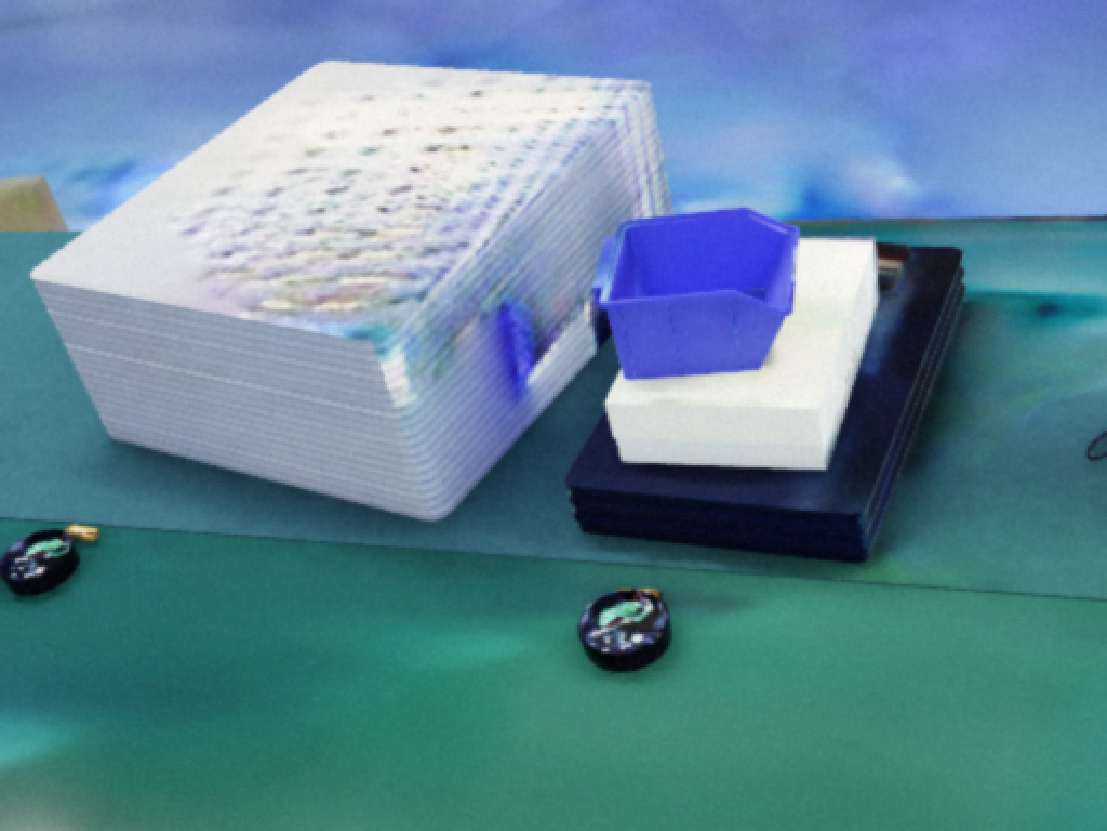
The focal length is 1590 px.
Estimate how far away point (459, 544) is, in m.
1.090
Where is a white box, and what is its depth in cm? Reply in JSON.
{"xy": [827, 358], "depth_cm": 100.8}
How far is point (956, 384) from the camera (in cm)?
111.4
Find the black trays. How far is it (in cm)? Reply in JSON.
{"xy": [790, 524], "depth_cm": 98.8}
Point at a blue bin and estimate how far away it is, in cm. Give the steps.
Position in the image: (682, 317)
Opposite edges: (594, 301), (795, 285)
Size in pixels = √((795 − 594)² + (301 − 285)²) = 202 px
Physical size ≈ 12.8 cm
Depth = focal length × physical size / size in pixels = 1590 × 12.8 / 202 = 100.8 cm
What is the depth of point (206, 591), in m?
1.111
